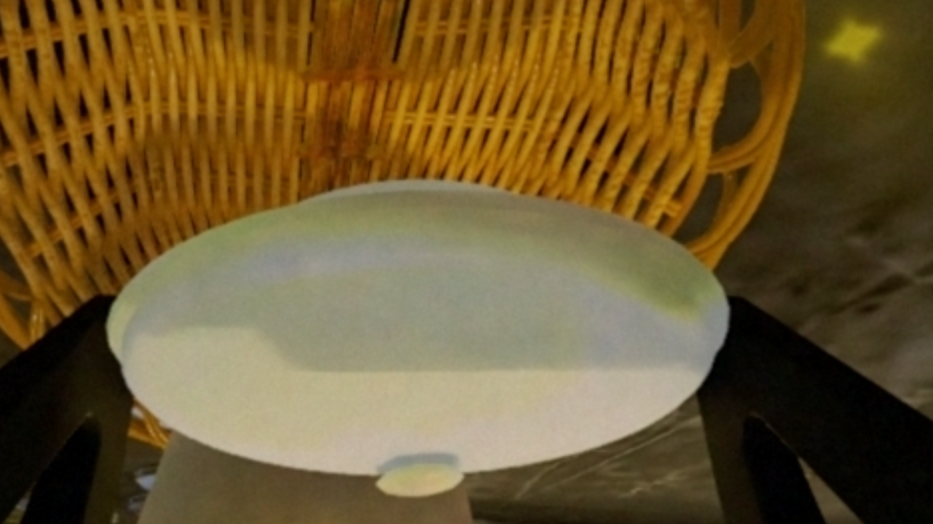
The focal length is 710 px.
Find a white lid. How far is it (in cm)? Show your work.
Pixel: (230, 359)
Opposite edges: (148, 409), (691, 254)
Apparent span = √((691 - 148)² + (409 - 254)²) = 565 px
True span ≈ 7.2 cm
Distance from the camera = focal length × true span / apparent span = 710 × 7.2 / 565 = 9.0 cm
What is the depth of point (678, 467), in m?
0.39
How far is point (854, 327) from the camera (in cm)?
26.4
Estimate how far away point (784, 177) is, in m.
0.20
